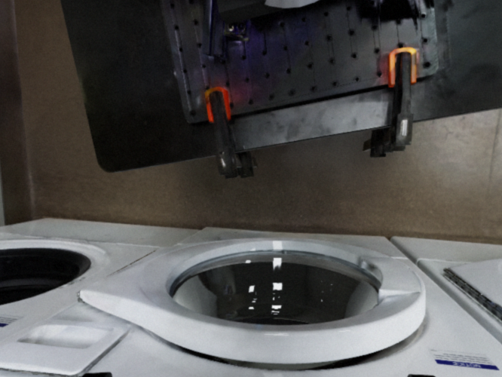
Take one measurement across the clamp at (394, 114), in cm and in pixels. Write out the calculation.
True size ≈ 15.0 cm
Opposite edges: (383, 156), (413, 48)
Size in pixels = √((413 − 383)² + (156 − 48)²) = 112 px
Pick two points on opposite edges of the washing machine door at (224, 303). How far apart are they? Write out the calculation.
True size ≈ 52.5 cm
Opposite edges: (88, 303), (425, 303)
Size in pixels = 425 − 88 = 337 px
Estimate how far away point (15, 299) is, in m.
0.94
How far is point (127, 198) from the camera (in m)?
1.23
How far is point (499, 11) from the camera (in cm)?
31.7
